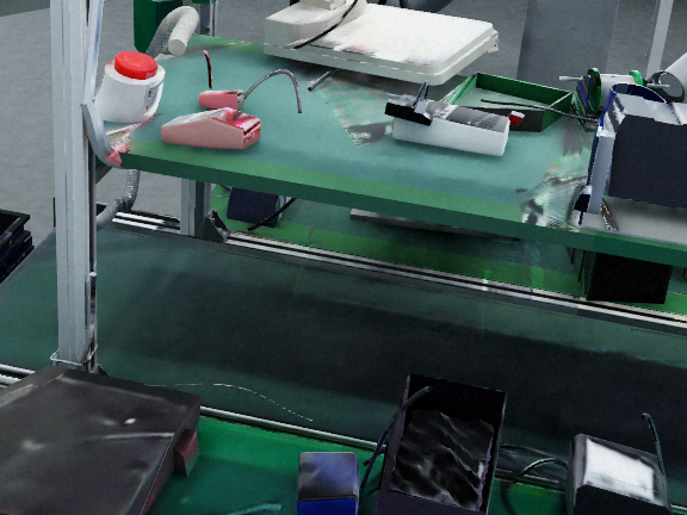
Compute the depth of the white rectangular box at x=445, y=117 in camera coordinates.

1.80 m

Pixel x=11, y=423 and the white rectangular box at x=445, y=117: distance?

0.67 m

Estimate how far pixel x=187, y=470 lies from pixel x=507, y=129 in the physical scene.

0.60 m

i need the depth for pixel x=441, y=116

1.80 m

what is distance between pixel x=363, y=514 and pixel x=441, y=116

0.52 m

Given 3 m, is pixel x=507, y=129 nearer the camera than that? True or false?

True

